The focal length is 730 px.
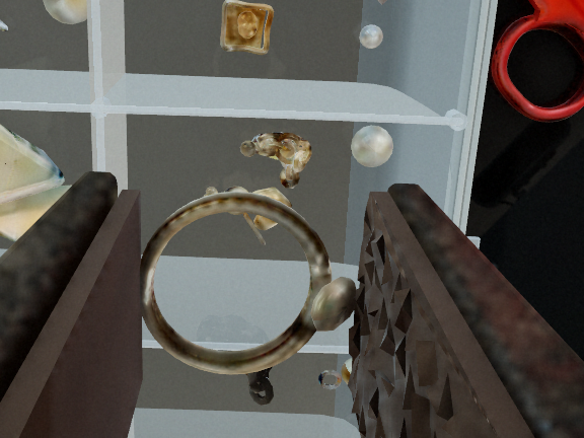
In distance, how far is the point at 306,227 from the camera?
0.264 ft

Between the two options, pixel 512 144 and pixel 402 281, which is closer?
pixel 402 281

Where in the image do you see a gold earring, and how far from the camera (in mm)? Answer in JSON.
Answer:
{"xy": [287, 157], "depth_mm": 165}

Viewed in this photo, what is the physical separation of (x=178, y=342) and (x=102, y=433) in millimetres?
23

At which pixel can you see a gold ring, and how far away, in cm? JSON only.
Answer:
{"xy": [326, 293], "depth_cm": 8.0}

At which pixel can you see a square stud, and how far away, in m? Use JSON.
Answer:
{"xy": [243, 37], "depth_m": 0.157}

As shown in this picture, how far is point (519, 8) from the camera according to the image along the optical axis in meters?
0.17

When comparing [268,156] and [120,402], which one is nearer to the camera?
[120,402]

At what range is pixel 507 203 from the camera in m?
0.18

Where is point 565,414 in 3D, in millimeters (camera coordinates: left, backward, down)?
(-15, -41, 11)

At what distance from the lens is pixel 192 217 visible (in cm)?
7.9

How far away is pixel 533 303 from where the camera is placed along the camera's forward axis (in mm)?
190

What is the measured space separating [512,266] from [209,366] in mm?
120

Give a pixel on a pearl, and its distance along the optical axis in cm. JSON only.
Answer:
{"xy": [377, 152], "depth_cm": 16.1}

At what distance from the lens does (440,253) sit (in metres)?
0.06

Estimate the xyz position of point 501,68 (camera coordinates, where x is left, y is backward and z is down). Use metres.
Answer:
(-0.046, -0.164, -0.033)

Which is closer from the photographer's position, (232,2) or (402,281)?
(402,281)

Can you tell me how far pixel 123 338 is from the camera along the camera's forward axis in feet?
0.23

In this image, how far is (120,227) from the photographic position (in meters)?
0.07

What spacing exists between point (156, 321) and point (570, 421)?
0.175 feet

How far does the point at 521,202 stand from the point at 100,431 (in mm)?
141
